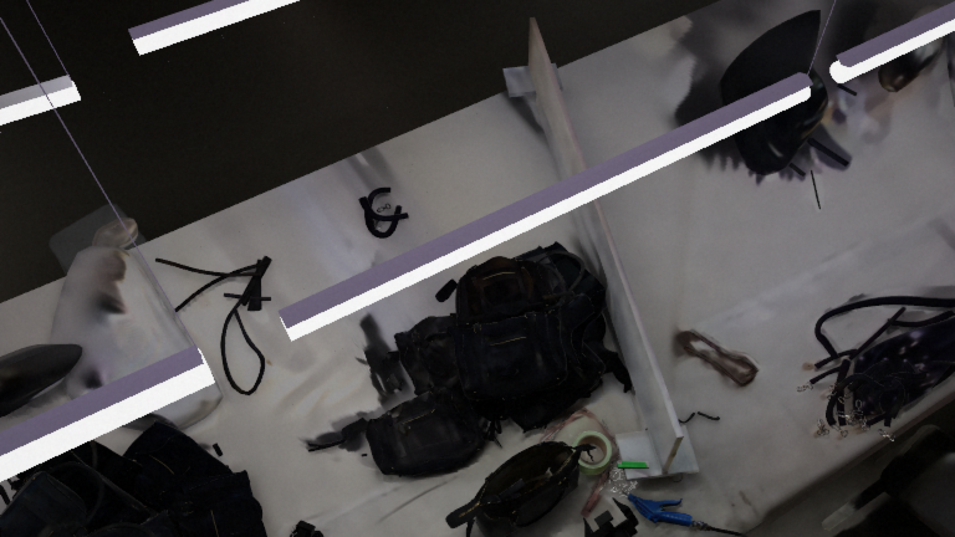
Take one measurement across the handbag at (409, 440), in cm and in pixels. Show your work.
True size ≈ 31.3 cm
Endpoints: (373, 457), (474, 412)
Size in the image = √((474 − 373)² + (457 − 412)²) = 111 px
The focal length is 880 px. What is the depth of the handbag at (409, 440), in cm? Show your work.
Depth = focal length × true size / size in the image = 880 × 31.3 / 111 = 248.1 cm
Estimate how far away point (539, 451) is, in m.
2.351
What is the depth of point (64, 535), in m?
2.153
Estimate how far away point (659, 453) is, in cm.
240.1
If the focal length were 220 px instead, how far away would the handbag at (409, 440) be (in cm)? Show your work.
Depth = focal length × true size / size in the image = 220 × 31.3 / 111 = 62.0 cm
